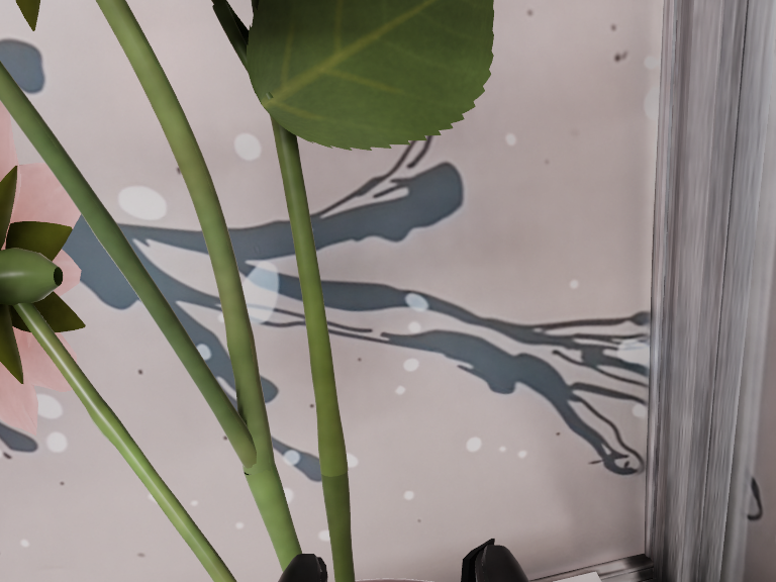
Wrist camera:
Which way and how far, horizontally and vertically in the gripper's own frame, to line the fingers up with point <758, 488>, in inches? 7.1 inches right, 7.4 inches down
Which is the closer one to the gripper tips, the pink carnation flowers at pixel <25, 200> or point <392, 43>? Point <392, 43>
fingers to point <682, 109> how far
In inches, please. About 10.4 inches
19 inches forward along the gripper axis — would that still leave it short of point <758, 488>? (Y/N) N
